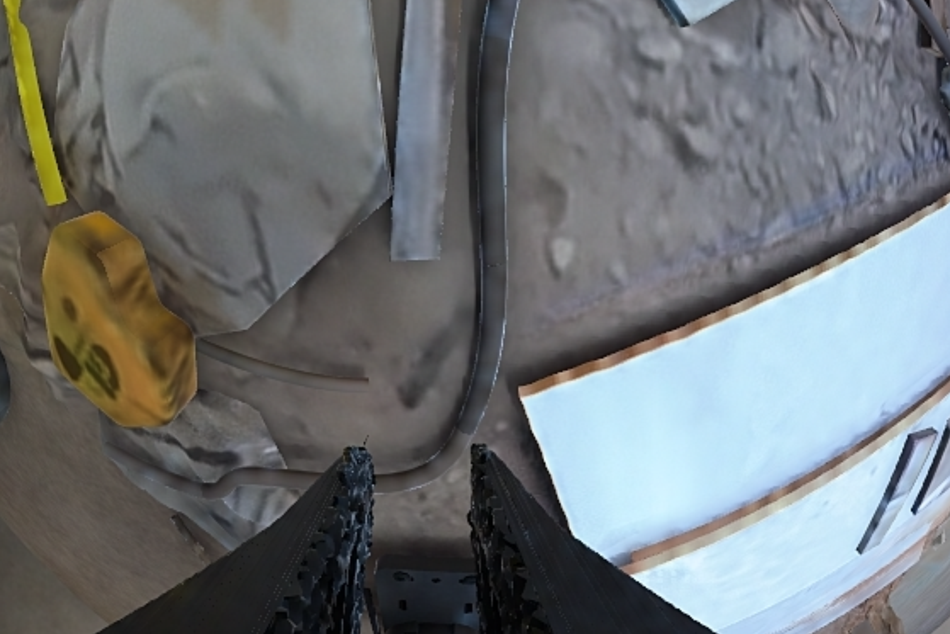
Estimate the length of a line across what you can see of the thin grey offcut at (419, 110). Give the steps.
Real span ≈ 1.8 cm
Endpoints: (397, 108), (451, 113)
Span in the image = √((451 - 397)² + (113 - 108)²) = 54 px
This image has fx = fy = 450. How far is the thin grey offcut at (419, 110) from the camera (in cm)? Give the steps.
Depth = focal length × real span / span in the image = 450 × 1.8 / 54 = 15.0 cm
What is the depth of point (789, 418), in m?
0.170
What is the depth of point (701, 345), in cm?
15.7
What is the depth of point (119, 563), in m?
0.294
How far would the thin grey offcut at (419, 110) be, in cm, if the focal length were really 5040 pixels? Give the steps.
Depth = focal length × real span / span in the image = 5040 × 1.8 / 54 = 168.0 cm
